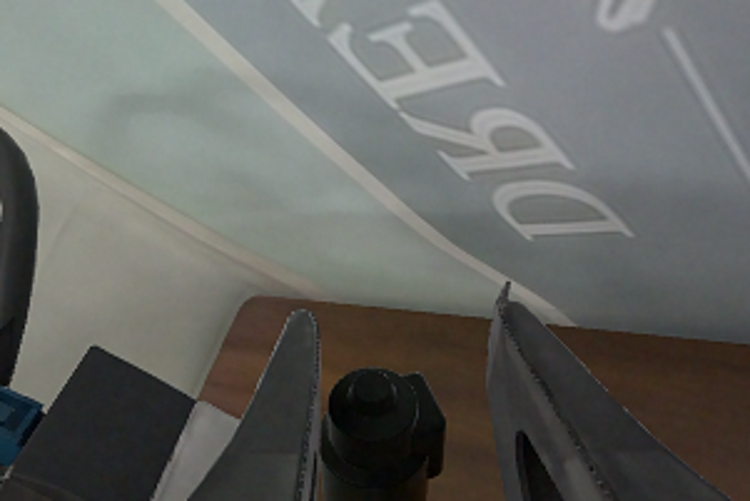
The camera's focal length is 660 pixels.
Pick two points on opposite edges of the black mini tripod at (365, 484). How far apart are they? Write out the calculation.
Real size ≈ 1.8 cm
Opposite edges: (322, 484), (427, 484)
Apparent size = 427 - 322 = 105 px
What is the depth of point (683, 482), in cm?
6.4
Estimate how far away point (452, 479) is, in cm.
37.1
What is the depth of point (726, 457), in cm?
28.6
